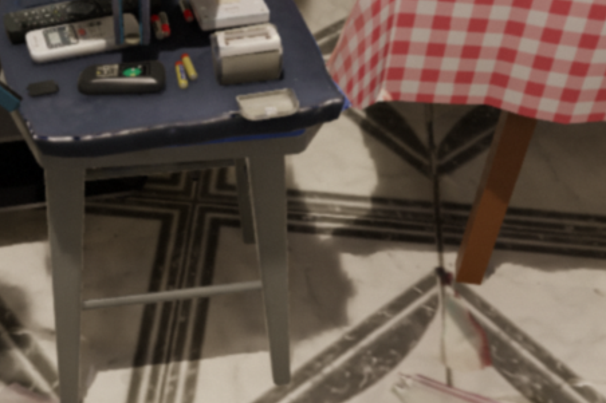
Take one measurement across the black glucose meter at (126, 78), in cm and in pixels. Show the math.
Actual span ≈ 9.7 cm
Endpoints: (77, 82), (166, 76)
Apparent span = √((166 - 77)² + (82 - 76)²) = 89 px
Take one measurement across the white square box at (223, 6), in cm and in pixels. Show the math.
Actual span ≈ 8.7 cm
Endpoints: (193, 10), (263, 1)
Apparent span = √((263 - 193)² + (10 - 1)²) = 71 px
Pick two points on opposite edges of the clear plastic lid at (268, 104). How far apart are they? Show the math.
Actual span ≈ 6.5 cm
Endpoints: (240, 109), (298, 100)
Apparent span = √((298 - 240)² + (109 - 100)²) = 59 px
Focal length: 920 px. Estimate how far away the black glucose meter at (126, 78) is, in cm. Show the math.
Depth = focal length × actual span / apparent span = 920 × 9.7 / 89 = 100.3 cm
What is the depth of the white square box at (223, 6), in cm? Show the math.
Depth = focal length × actual span / apparent span = 920 × 8.7 / 71 = 112.7 cm
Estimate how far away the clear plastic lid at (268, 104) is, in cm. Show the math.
Depth = focal length × actual span / apparent span = 920 × 6.5 / 59 = 101.4 cm
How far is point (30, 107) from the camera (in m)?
1.009
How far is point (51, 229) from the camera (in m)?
1.150
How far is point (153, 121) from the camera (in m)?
0.990
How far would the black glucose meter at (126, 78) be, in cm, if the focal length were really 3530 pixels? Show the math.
Depth = focal length × actual span / apparent span = 3530 × 9.7 / 89 = 384.7 cm
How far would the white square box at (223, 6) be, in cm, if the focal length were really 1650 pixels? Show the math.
Depth = focal length × actual span / apparent span = 1650 × 8.7 / 71 = 202.2 cm
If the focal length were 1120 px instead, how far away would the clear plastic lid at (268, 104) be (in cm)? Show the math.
Depth = focal length × actual span / apparent span = 1120 × 6.5 / 59 = 123.4 cm
